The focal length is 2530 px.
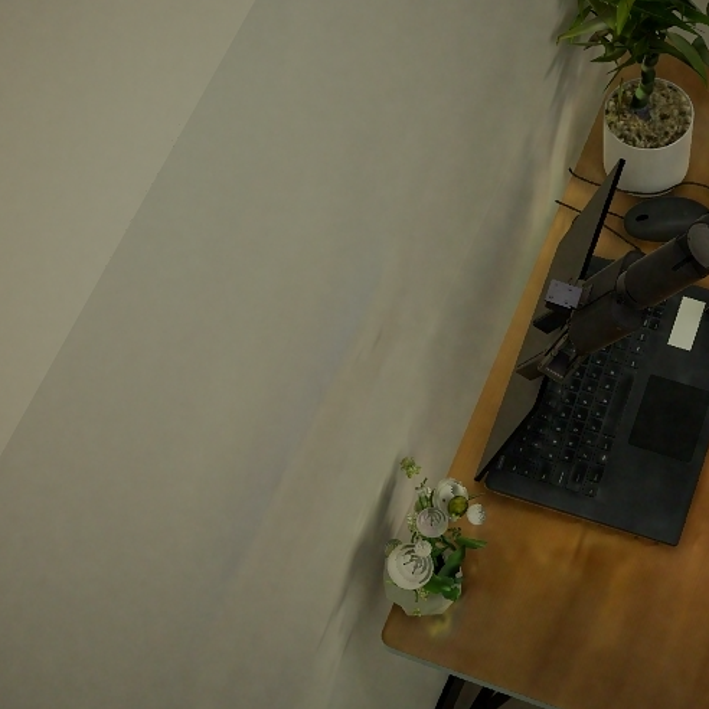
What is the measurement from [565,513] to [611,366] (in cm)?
19.5

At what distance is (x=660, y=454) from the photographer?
2895 millimetres

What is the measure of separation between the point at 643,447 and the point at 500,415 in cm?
16.9

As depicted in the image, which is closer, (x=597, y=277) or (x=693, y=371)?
(x=597, y=277)

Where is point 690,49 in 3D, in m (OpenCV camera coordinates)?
(0.379, -0.343, 2.852)

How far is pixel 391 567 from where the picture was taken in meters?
2.695

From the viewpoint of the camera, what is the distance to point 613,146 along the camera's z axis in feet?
9.945

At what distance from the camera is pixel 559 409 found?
2920 millimetres

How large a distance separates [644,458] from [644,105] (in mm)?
435

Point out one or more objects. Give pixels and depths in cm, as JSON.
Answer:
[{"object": "tall plant", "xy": [657, 120], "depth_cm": 302.2}, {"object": "white flowers", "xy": [424, 590], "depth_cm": 275.0}]

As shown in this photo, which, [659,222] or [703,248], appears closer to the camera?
[703,248]

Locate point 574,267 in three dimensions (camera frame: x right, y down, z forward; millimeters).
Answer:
(245, -97, 2821)

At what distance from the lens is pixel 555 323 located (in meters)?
2.724

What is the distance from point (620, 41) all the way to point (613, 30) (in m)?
0.017

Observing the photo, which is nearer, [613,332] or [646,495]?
[613,332]

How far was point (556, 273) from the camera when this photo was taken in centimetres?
293.4

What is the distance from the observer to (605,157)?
307.9 centimetres

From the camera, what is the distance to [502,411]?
2886mm
